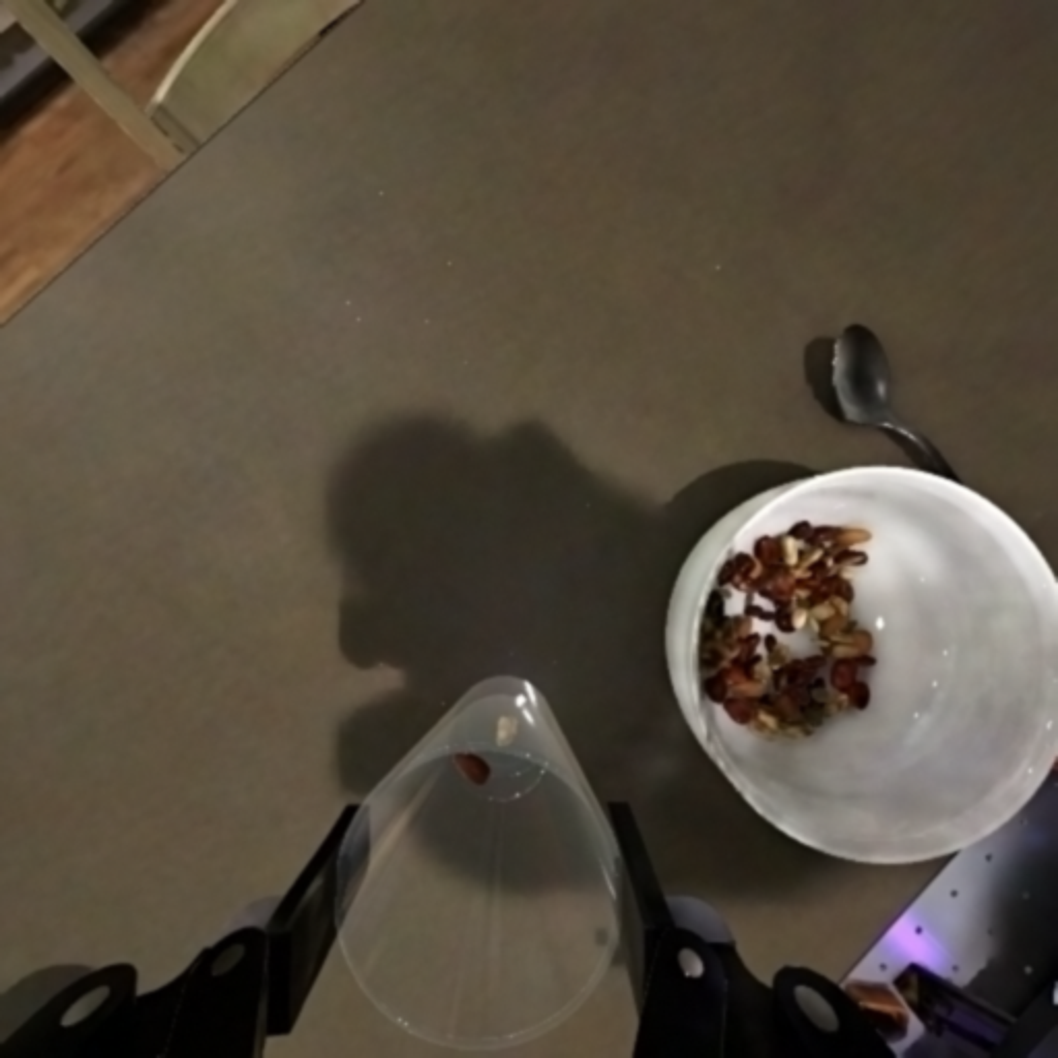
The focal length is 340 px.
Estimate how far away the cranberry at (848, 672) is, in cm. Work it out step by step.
Physical size ~ 4.5 cm
Opposite edges: (847, 623), (849, 706)
Size in the image = sqrt((849 - 847)**2 + (706 - 623)**2) = 83 px
Depth = focal length * physical size / size in the image = 340 * 4.5 / 83 = 18.4 cm
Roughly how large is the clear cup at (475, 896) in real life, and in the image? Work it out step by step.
Physical size ~ 7.8 cm
Opposite edges: (372, 1001), (588, 784)
Size in the image = sqrt((588 - 372)**2 + (1001 - 784)**2) = 306 px
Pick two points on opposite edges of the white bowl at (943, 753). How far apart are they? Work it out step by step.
Physical size ~ 16.3 cm
Opposite edges: (861, 467), (861, 861)
Size in the image = 861 - 467 = 394 px
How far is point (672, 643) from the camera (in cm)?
15.6
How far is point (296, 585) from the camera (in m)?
0.205
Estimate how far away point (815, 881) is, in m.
0.206
